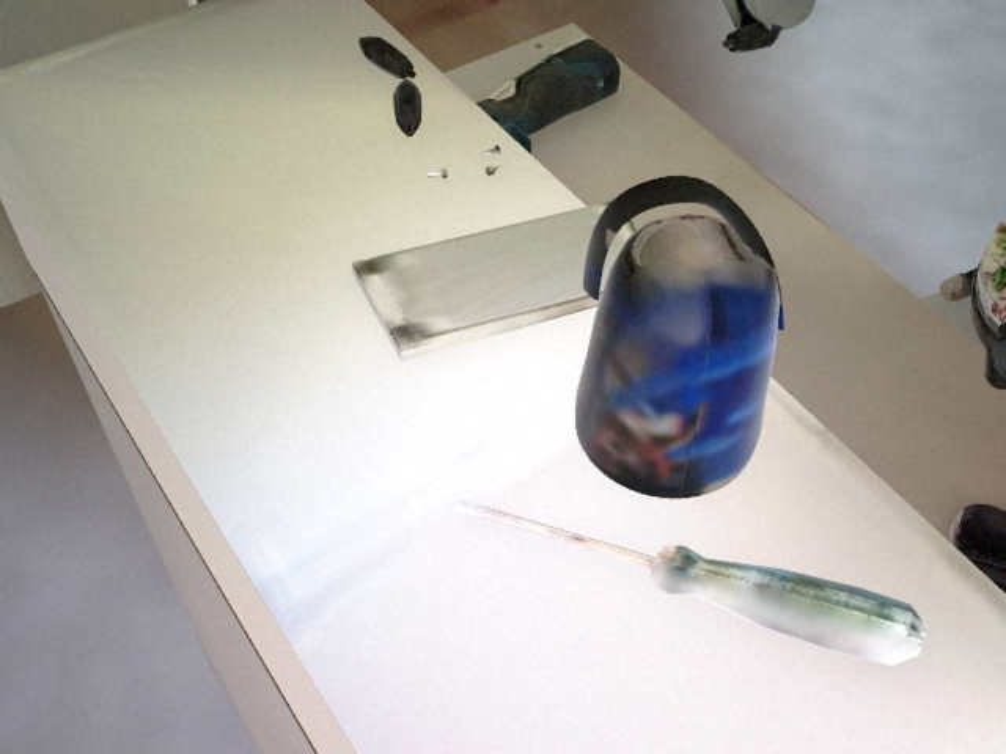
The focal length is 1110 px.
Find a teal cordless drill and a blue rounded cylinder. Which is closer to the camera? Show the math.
Teal cordless drill: at (558, 79), depth ≈ 96.7 cm
Blue rounded cylinder: at (695, 435), depth ≈ 52.8 cm
Depths: 52.8 < 96.7
Closer to the camera: blue rounded cylinder
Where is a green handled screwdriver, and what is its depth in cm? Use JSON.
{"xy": [752, 588], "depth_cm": 50.5}
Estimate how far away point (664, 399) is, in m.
0.512
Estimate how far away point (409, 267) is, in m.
0.654
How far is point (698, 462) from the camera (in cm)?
54.2
